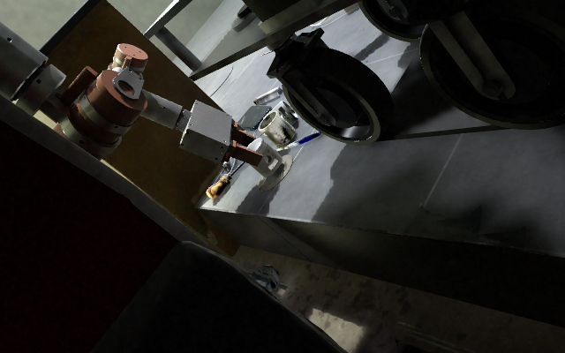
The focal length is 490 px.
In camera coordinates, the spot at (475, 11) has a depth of 0.470 m.
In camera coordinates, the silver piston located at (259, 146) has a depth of 0.965 m.
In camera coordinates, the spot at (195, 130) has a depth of 0.890 m.
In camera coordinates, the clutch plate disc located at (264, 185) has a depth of 1.014 m.
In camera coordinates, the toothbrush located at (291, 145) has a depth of 1.031 m.
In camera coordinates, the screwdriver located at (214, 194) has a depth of 1.146 m.
